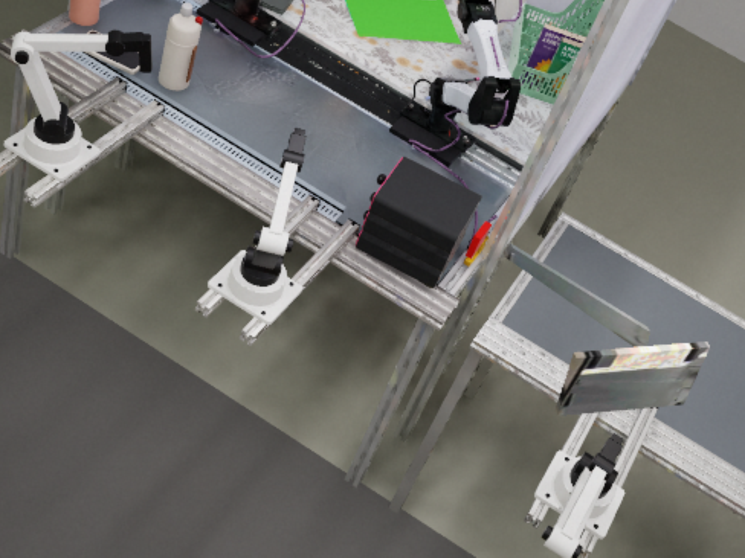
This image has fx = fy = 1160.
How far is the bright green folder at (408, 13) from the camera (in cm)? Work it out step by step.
Actual size ≈ 31.4 cm
Opposite edges: (348, 8), (450, 17)
Size in pixels = √((450 − 348)² + (17 − 8)²) = 102 px
Distance from the camera = focal length × actual size ÷ size in pixels = 1160 × 31.4 ÷ 102 = 357.1 cm
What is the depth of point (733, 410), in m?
2.640
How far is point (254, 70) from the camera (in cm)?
295.3
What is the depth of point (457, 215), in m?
2.530
